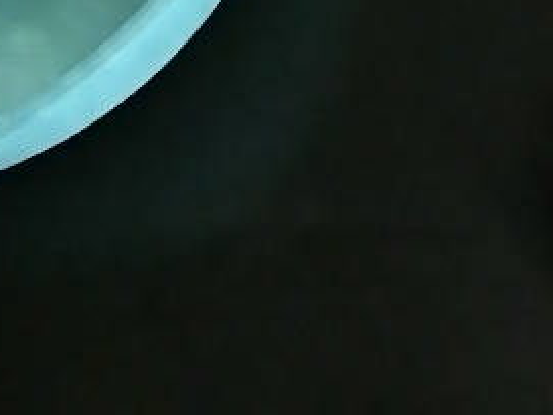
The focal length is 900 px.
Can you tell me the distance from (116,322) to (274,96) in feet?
0.187

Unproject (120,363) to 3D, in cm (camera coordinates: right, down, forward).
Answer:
(-3.2, 3.2, 18.8)

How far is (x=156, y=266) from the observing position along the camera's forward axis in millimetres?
189

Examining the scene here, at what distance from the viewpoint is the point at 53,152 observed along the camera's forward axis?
0.194 meters

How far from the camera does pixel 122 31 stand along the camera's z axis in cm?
12.5

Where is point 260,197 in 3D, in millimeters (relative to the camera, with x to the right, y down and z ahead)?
(-3, -2, 189)

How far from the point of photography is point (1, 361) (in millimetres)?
190

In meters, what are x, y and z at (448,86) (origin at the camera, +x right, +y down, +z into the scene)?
(0.036, -0.025, 0.187)

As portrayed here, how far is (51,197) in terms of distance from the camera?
0.193 m

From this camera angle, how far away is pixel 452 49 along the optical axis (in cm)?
18.8

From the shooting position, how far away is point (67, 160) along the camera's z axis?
0.193m

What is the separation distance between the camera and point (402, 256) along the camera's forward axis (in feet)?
0.606

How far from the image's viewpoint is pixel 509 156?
0.185 m
